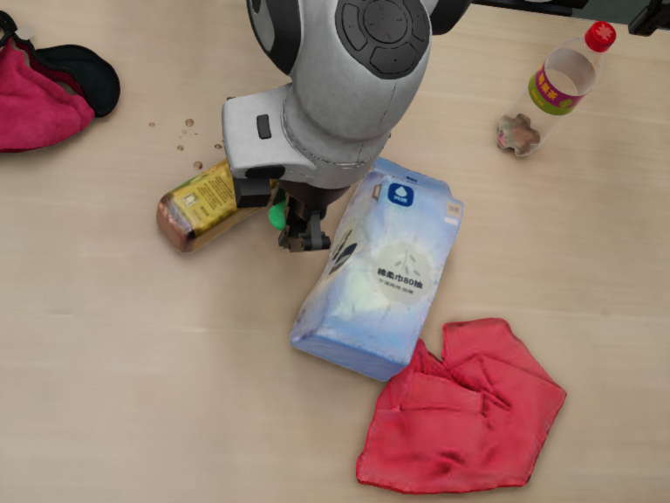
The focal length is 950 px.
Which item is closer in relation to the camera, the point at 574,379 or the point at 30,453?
the point at 30,453

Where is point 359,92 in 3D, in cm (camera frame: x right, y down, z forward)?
(1.7, -10.9, 65.4)

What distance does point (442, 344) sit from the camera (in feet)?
3.57

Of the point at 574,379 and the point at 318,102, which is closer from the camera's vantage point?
the point at 318,102

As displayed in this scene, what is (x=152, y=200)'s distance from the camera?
3.491 feet

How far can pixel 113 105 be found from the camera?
1.08 metres

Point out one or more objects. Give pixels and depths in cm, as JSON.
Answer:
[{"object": "clear drink bottle", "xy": [557, 95], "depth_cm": 106.8}, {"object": "blue tissue pack", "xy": [382, 292], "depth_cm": 100.4}, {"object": "red cloth", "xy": [461, 426], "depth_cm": 102.3}]

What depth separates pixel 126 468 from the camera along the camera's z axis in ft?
3.13

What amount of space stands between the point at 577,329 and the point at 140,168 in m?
0.55

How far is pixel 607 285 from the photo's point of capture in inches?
46.00

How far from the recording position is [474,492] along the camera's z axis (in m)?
1.03

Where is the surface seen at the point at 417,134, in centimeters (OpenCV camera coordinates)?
(10.2, -14.4, 118.0)

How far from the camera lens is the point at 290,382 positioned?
3.371ft

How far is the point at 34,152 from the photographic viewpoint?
105.1cm

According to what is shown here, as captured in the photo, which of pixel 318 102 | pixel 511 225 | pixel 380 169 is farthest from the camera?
pixel 511 225

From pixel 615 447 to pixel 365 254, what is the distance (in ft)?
1.22

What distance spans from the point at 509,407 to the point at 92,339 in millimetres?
458

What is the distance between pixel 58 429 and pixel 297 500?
0.25m
